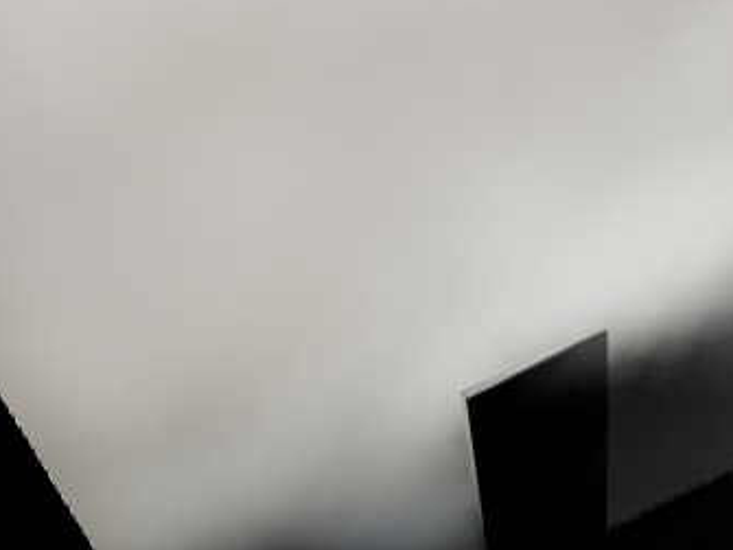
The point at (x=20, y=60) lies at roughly 24.3 inches from the camera.
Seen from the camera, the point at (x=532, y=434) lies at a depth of 40.0 inches.
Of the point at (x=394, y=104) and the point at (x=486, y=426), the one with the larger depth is the point at (x=486, y=426).
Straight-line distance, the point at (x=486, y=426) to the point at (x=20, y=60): 19.8 inches.
